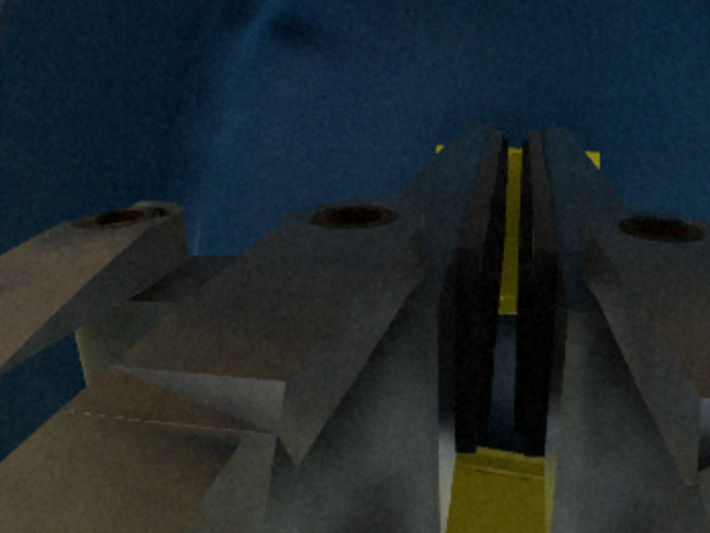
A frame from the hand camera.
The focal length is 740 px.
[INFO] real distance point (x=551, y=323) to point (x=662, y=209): 9.1 centimetres
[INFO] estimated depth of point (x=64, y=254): 4.7 centimetres
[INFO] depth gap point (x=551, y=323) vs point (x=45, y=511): 4.0 centimetres
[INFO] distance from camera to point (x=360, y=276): 3.9 centimetres
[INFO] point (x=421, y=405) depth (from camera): 4.9 centimetres
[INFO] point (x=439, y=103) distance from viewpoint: 15.0 centimetres
